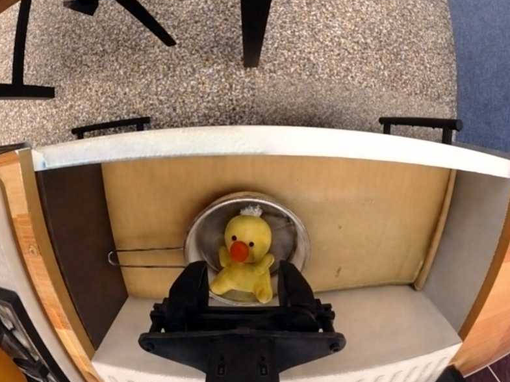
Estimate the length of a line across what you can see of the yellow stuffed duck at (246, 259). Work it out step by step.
Physical size ≈ 6.8 cm
Endpoints: (241, 290), (256, 207)
Size in pixels = √((256 − 241)² + (290 − 207)²) = 84 px
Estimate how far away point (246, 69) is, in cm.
53.9
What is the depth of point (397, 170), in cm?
18.9
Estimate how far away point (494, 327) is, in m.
0.15
